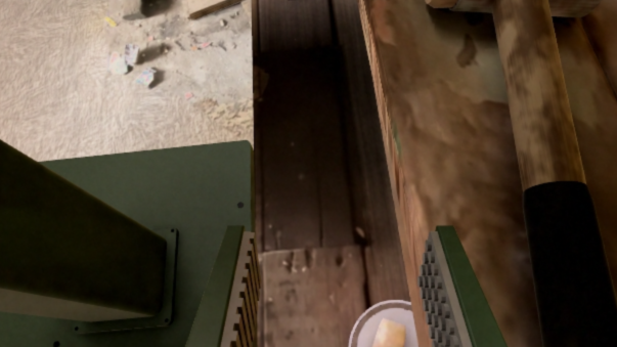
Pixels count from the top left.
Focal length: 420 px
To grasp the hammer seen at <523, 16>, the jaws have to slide right.
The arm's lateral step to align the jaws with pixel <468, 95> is 87 mm to the right.
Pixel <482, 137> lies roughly 166 mm from the fingertips.
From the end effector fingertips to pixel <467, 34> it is 221 mm.
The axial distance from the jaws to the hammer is 167 mm.
